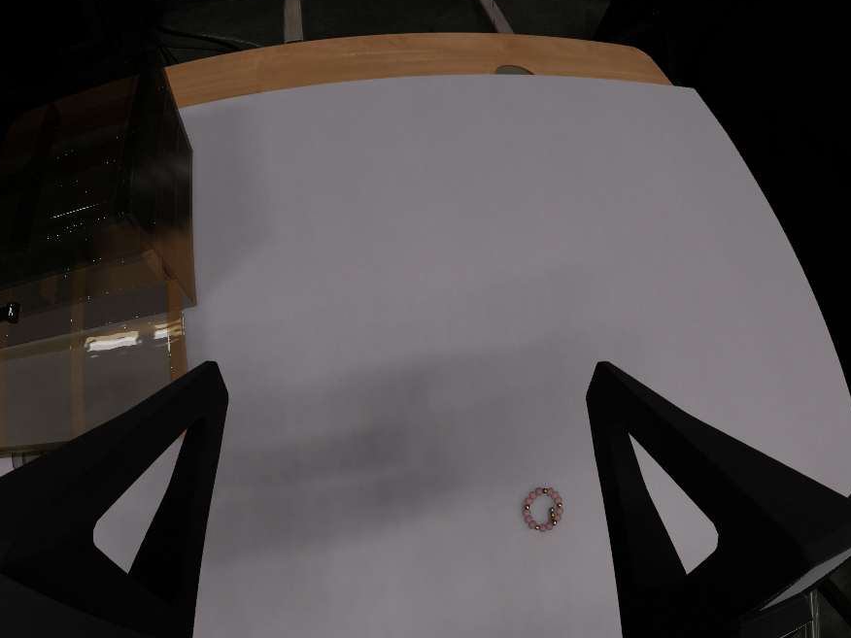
<question>Does the spot at pixel (277, 518) lie left or right of the jaws?</question>
<answer>left</answer>
<question>Compute the depth of the spot at pixel (687, 219) in camera coordinates. Use inches. Just the number.</question>
<answer>14</answer>
<question>Would you say the spot at pixel (775, 345) is left or right of the gripper?</question>
<answer>right</answer>
<question>Relative to where the hand is now, is the spot at pixel (687, 219) left or right?</question>
<answer>right</answer>
<question>Depth of the spot at pixel (277, 518) from the viewer? Use inches. Just the number.</question>
<answer>8</answer>
<question>How far must the end effector move forward until its tips are level with the spot at pixel (775, 345)? Use inches. Just the number.</question>
<answer>6</answer>
